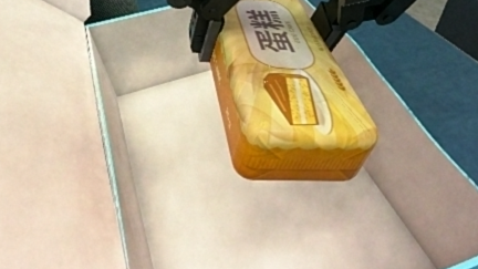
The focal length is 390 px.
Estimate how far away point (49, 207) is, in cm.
19.5
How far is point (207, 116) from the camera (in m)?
0.40
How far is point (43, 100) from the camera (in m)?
0.25
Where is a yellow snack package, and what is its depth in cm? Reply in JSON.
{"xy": [311, 123], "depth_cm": 16.2}
